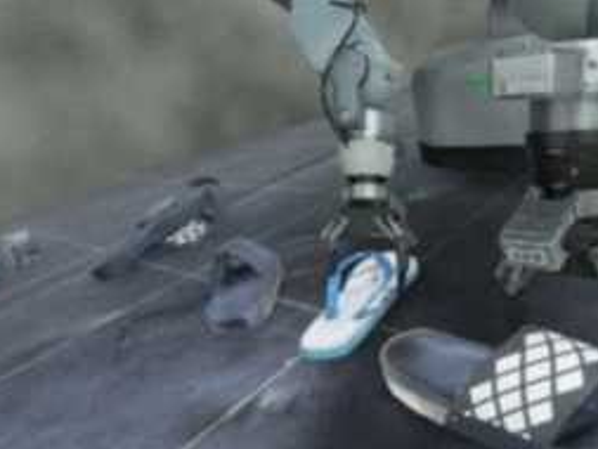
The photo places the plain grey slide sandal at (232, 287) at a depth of 83.1 cm.
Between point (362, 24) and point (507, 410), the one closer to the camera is point (507, 410).
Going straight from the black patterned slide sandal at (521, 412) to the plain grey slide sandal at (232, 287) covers 55.6 cm.
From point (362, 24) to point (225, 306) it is 45.3 cm.
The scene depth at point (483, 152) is 89.1 cm.
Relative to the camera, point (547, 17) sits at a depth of 30.4 cm.
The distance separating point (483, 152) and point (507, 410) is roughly 63.8 cm.
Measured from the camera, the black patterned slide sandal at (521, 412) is 34.3 cm away.
